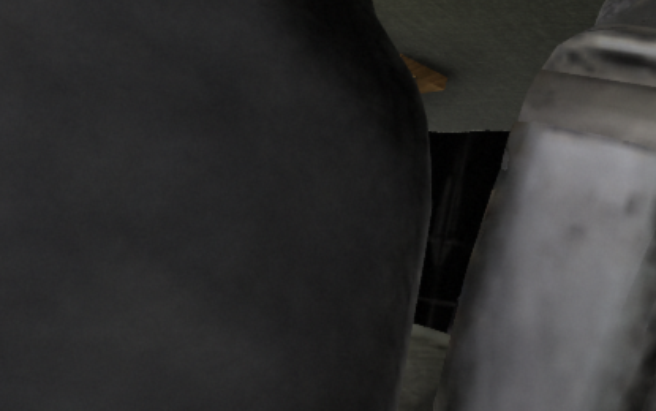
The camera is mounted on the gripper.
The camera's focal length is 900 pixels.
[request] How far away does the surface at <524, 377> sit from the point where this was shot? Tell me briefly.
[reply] About 61 mm from the camera.
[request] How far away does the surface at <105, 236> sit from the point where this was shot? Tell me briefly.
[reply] About 43 mm from the camera.
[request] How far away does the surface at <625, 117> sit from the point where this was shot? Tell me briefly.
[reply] About 64 mm from the camera.
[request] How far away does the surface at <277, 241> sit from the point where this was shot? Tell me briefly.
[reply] About 46 mm from the camera.
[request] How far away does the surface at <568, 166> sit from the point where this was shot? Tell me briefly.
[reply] About 62 mm from the camera.
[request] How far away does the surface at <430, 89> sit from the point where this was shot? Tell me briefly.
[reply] About 554 mm from the camera.
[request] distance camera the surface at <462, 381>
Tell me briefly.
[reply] Looks like 64 mm.
